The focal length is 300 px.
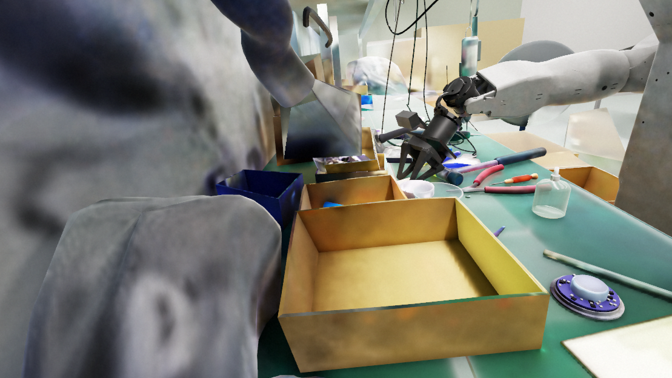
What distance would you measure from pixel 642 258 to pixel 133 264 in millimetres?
538

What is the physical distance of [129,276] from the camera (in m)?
0.172

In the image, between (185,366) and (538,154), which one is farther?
(538,154)

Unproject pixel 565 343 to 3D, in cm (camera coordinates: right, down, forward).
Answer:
(21.0, 14.2, 27.1)

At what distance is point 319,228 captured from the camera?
0.427 m

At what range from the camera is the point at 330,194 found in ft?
1.845

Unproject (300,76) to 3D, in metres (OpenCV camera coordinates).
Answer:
(-0.053, -0.172, 0.454)

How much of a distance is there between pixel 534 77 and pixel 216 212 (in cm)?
62.9

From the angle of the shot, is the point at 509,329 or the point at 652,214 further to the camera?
the point at 652,214

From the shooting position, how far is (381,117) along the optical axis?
137.5 centimetres

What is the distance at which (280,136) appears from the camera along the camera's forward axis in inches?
32.82

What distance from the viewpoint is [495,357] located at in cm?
26.9

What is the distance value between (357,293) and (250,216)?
16.2 centimetres

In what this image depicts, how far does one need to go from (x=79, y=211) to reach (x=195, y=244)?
0.101 meters

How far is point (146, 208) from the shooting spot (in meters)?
0.229

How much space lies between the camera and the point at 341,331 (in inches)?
9.90

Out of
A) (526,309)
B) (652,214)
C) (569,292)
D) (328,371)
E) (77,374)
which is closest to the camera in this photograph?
(77,374)
